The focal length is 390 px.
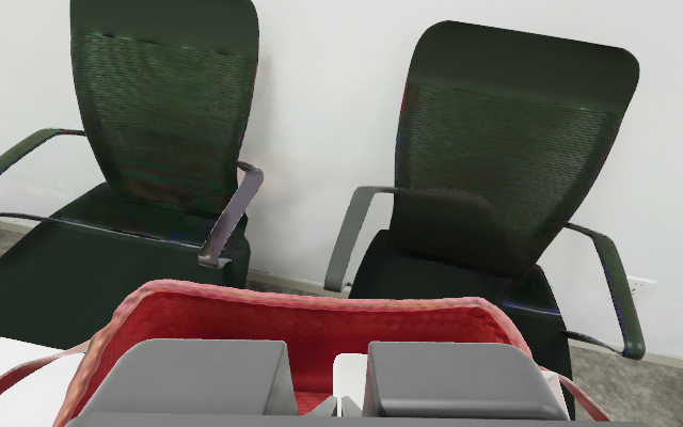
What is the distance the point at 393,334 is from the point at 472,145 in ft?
1.896

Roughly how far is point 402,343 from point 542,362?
0.981 m

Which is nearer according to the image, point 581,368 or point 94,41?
point 94,41

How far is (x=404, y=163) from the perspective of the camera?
0.869 metres

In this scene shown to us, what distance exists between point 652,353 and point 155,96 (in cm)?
177.5

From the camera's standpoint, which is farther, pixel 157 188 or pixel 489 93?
pixel 157 188

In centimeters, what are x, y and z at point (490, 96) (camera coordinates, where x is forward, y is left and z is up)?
(82.4, -31.5, 24.8)

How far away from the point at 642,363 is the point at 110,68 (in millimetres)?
1896

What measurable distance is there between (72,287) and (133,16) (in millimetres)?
620

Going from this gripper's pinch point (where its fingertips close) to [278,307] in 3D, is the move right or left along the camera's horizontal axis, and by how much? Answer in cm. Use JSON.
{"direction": "left", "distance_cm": 6.0}

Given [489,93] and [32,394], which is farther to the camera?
[489,93]

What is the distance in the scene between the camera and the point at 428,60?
802mm

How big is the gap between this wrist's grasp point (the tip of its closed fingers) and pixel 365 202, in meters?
0.705

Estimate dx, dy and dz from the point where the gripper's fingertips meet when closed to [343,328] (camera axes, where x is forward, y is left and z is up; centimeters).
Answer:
(24.4, -0.3, -4.2)

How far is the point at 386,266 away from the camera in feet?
3.394

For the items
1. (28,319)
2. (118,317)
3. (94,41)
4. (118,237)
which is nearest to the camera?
(118,317)

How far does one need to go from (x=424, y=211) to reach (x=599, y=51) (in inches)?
18.17

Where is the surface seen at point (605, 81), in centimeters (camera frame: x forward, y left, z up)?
(77.4, -52.5, 26.2)

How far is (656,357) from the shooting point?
1.380 meters

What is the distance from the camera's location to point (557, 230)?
2.877ft

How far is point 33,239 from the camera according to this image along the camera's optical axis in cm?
98.0

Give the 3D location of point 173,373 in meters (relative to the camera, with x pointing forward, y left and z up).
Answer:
(0.043, 0.019, -0.018)

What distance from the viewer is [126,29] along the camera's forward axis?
0.870 m

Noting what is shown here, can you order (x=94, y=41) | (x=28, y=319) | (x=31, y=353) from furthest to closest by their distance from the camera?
1. (x=94, y=41)
2. (x=28, y=319)
3. (x=31, y=353)

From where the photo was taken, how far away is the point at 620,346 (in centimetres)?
137.7

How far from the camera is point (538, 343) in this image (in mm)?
902

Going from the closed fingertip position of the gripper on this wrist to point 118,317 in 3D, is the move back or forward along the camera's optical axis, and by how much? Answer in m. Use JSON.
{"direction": "forward", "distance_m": 0.182}
